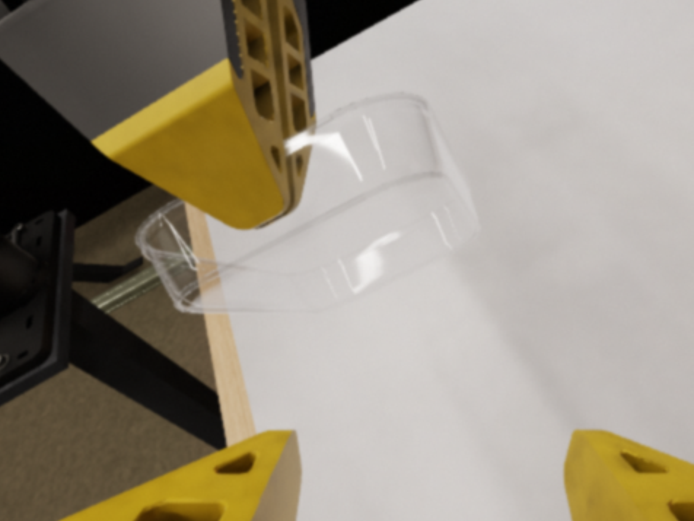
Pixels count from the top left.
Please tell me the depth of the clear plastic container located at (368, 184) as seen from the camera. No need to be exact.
13cm.
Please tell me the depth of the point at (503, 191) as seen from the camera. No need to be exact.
39cm.
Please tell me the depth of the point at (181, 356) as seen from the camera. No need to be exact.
130cm.
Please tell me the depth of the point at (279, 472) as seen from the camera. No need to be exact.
9cm.
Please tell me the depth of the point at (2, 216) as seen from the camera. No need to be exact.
148cm.
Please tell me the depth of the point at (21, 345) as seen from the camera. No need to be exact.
46cm.
